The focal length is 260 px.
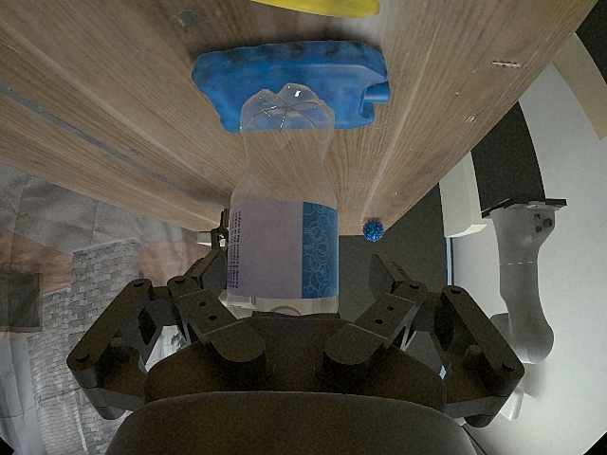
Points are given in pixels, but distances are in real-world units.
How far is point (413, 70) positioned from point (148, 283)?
0.22 meters

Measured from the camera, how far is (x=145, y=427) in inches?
0.89

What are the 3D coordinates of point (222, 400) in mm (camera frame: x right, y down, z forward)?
(-10, 21, 26)

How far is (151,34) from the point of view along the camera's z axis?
4.78 inches

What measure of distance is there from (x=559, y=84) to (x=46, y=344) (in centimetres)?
201.7

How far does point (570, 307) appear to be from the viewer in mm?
720

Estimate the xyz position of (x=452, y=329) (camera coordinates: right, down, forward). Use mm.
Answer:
(66, 45, 97)

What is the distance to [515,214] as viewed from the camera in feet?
1.60

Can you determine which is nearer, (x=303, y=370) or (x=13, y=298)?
(x=303, y=370)

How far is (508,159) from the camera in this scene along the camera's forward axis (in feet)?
1.62

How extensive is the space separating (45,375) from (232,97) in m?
0.68

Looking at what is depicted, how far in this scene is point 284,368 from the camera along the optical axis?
0.204 feet

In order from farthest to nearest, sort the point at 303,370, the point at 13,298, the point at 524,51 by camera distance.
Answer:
1. the point at 13,298
2. the point at 524,51
3. the point at 303,370

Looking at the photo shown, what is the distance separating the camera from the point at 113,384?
0.05 metres

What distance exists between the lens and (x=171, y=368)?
57mm

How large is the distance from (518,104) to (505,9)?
0.68 m

